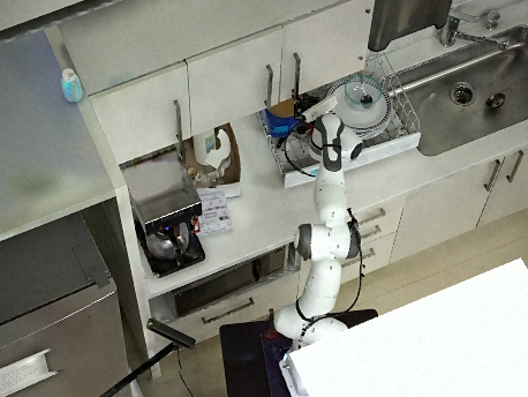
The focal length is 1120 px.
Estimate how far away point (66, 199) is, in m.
3.439
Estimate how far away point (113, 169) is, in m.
3.475
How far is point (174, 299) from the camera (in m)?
4.446
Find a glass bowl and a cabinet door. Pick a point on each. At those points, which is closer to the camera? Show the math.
Glass bowl: at (376, 94), depth ≈ 449.8 cm
Cabinet door: at (132, 129), depth ≈ 384.0 cm
Comparison: 384.0 < 449.8
Closer: cabinet door
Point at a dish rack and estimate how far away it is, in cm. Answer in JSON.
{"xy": [370, 157], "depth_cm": 440.3}
